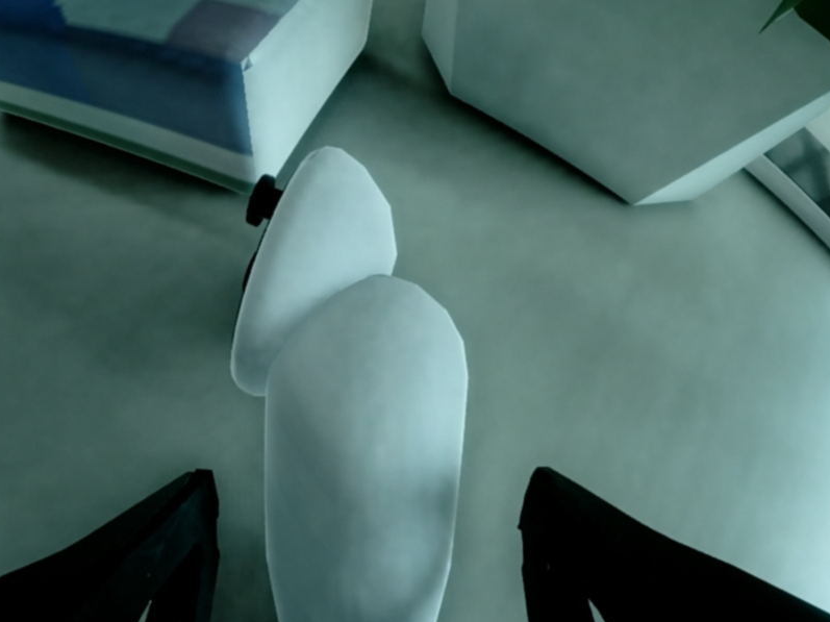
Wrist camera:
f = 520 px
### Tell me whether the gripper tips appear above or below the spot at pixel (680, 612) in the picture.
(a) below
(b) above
(b)

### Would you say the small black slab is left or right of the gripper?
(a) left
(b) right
(b)

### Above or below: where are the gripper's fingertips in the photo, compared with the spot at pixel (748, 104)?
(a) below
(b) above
(a)

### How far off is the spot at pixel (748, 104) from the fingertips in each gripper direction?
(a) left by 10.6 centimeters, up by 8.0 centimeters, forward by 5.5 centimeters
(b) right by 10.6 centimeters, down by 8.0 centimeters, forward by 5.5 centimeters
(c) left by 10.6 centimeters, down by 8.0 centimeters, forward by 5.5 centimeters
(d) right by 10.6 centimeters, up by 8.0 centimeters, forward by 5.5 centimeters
(d)

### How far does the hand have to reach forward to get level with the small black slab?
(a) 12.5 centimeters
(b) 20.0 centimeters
(a)

